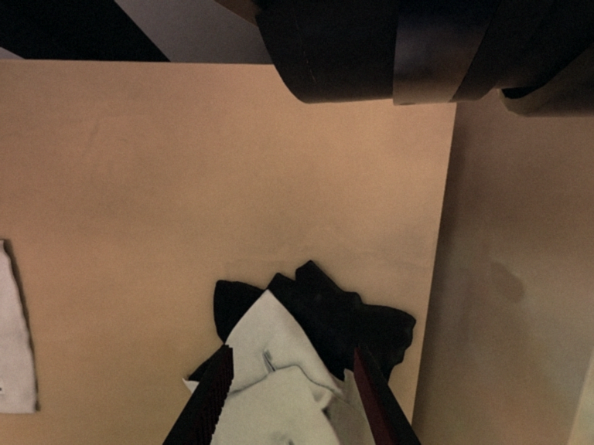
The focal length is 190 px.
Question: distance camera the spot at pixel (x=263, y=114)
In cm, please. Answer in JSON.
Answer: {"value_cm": 26.6}

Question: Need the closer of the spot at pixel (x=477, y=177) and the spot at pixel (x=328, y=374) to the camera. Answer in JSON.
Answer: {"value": "spot at pixel (x=328, y=374)"}

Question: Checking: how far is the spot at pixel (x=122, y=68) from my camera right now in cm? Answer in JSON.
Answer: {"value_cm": 25.7}

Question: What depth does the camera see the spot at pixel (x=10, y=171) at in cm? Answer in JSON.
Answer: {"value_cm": 27.4}

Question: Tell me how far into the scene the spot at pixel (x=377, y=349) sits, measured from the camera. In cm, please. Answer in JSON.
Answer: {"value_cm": 27.6}

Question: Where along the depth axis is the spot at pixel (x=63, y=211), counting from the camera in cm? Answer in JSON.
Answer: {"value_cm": 28.3}

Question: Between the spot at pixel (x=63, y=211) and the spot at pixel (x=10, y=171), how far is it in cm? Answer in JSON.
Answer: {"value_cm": 8.8}

